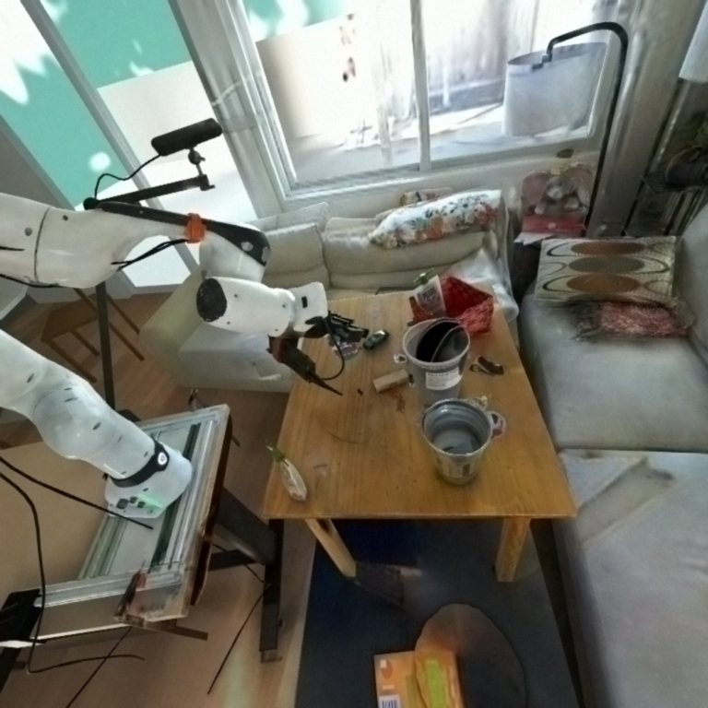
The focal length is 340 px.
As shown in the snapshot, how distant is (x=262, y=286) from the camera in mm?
562

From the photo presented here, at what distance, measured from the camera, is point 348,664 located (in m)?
0.832

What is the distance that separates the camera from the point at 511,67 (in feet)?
4.504

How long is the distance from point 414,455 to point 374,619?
0.584 meters

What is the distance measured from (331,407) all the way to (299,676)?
0.697 m

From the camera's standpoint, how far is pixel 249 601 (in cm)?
132.3

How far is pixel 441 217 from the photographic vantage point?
1750 mm

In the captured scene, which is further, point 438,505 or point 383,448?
point 383,448

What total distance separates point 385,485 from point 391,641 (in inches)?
22.16

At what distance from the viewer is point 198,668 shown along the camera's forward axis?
1.209 meters

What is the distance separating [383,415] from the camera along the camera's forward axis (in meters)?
0.680

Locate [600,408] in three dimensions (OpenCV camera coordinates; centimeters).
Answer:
(87.2, 19.4, 119.4)

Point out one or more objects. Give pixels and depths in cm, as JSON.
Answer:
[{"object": "arc lamp", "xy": [560, 103], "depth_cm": 133.2}, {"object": "potted plant", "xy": [682, 175], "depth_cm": 152.6}, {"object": "patterned cushion", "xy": [610, 274], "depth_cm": 137.1}]

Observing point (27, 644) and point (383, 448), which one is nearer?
point (383, 448)

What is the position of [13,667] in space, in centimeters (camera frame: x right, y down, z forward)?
(-129.1, 118.9, 127.9)

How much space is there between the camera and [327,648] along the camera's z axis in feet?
2.825

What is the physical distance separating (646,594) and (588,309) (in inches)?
40.85

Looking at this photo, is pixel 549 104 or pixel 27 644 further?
pixel 549 104
